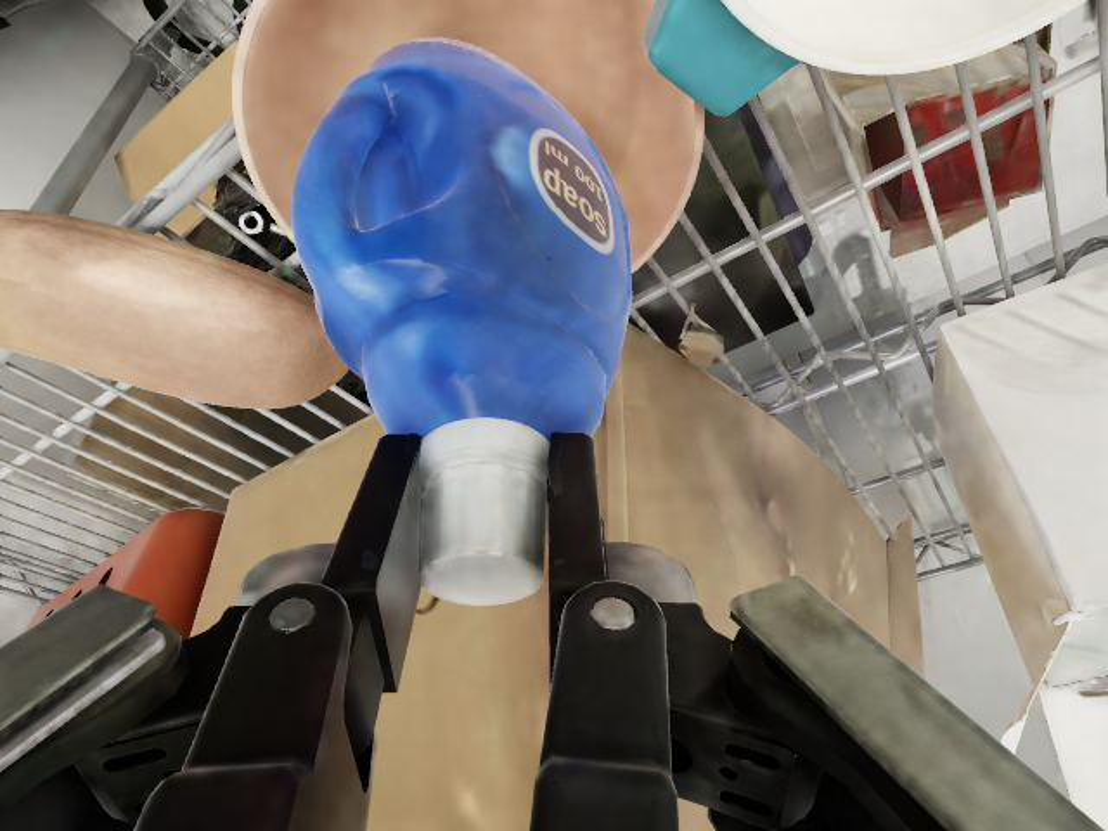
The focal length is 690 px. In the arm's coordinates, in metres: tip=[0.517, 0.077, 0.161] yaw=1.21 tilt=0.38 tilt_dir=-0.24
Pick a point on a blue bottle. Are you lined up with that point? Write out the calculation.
Blue bottle: pixel (499, 295)
Spot straight below the gripper: (492, 153)
Error right in the image ≈ 0.004 m
Error up in the image ≈ 0.025 m, after correcting for the viewing angle (in raw pixels, the point is below the landing spot)
Image right, in the arm's axes = (cos(yaw), sin(yaw)) = (cos(1.21), sin(1.21)) = (0.353, 0.936)
Image up, in the arm's axes = (-sin(yaw), cos(yaw)) = (-0.936, 0.353)
Move = error right × image right + error up × image up = 0.004 × (0.353, 0.936) + 0.025 × (-0.936, 0.353) = (-0.022, 0.013) m
New position = tip + move = (0.517, 0.077) + (-0.022, 0.013) = (0.495, 0.090) m
Distance to move = √((-0.022)² + 0.013²) = 0.026 m
Lined up (within 0.02 m)? 0.026 ≥ 0.02, so no
